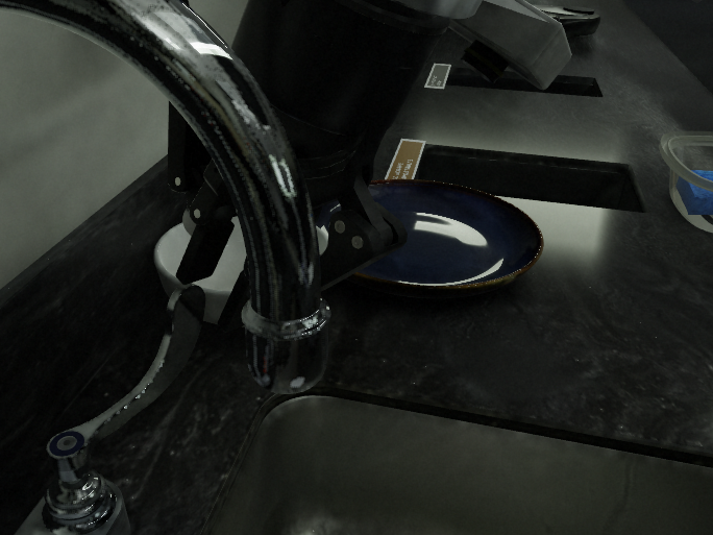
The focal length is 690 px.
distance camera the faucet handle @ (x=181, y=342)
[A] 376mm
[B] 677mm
[A]
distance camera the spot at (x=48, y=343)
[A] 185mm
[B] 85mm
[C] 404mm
[C]
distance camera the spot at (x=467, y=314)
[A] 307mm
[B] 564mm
[B]
